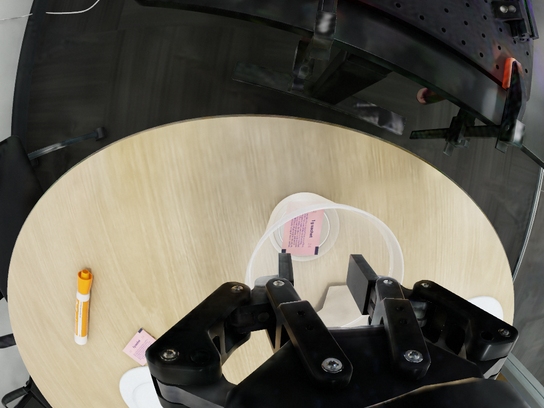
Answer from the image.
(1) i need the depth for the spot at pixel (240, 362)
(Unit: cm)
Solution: about 29 cm
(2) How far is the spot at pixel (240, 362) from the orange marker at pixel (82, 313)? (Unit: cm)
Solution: about 20 cm
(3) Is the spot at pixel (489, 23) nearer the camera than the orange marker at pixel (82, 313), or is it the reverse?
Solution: the spot at pixel (489, 23)
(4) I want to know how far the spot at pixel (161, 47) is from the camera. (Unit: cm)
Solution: about 86 cm
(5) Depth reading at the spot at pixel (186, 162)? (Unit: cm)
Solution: about 24 cm
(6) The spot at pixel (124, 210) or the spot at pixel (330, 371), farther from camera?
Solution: the spot at pixel (124, 210)
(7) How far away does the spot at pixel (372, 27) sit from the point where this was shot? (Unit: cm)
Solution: about 20 cm
